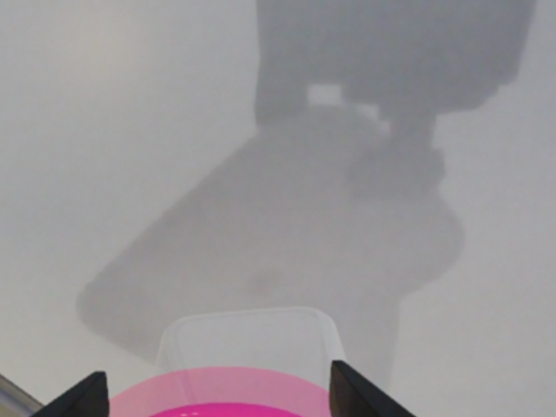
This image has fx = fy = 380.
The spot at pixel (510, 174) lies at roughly 0.248 m from the camera.
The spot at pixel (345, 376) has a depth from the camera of 0.094 m.
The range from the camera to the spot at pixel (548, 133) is 0.233 m.
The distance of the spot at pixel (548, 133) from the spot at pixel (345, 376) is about 0.211 m.
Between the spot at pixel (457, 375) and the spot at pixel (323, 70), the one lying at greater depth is the spot at pixel (457, 375).
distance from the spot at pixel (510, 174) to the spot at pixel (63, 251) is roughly 0.290 m
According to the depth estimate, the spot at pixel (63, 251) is 0.249 m from the camera.
